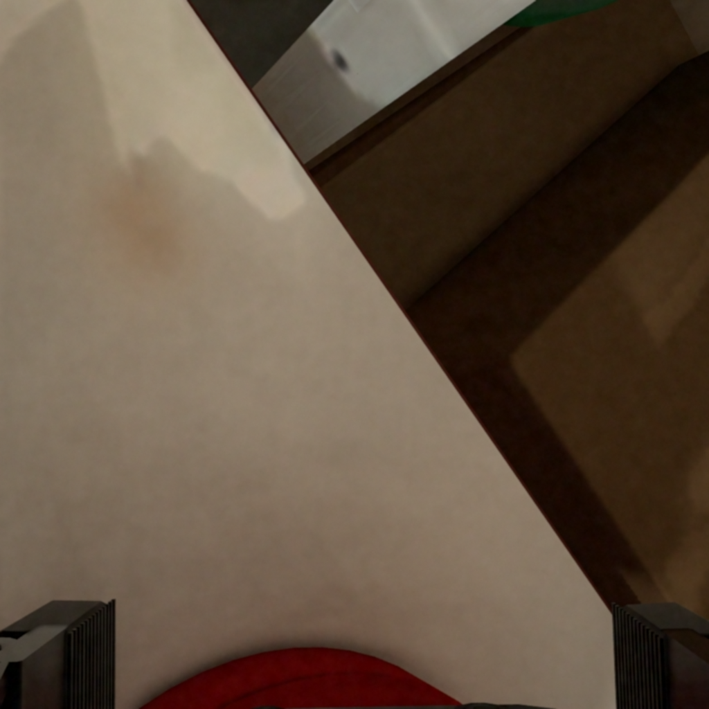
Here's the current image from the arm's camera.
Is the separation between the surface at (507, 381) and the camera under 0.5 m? yep
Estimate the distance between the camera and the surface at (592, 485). 0.297 m
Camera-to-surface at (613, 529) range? 0.305 m
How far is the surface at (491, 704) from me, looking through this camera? 0.060 m
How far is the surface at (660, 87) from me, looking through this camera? 0.518 m
